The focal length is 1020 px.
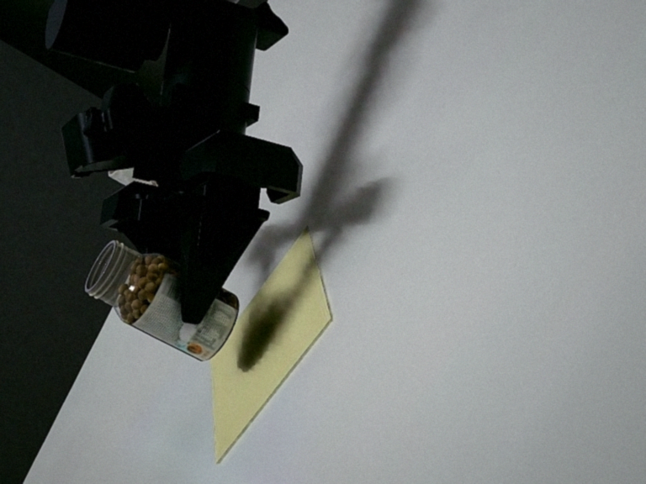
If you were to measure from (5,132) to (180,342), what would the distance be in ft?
6.007

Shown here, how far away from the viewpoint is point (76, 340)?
7.733 feet

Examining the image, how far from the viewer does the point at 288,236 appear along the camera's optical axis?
2.317ft

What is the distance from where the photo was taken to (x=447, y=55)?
62.5 centimetres

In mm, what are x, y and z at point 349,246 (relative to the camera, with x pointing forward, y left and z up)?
(607, -16, -3)

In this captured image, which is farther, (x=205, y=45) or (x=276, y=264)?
(x=276, y=264)

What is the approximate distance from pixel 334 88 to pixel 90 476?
366 mm

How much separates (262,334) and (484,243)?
0.218m

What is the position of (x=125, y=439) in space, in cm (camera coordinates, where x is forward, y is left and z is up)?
(79.0, 15.3, -15.3)

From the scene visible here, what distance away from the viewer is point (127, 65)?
636 mm

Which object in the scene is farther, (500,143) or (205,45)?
(205,45)

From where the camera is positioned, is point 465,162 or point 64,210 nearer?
point 465,162

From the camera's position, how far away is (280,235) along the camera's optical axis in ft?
2.363

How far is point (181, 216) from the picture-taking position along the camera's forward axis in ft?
1.960

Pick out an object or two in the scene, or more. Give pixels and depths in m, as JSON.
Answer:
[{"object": "clear jar", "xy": [150, 309], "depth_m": 0.603}, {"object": "yellow paper square", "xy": [247, 354], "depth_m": 0.657}]

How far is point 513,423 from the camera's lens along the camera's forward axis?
39.0 cm

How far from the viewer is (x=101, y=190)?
7.862ft

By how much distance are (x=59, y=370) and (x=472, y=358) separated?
6.659 ft
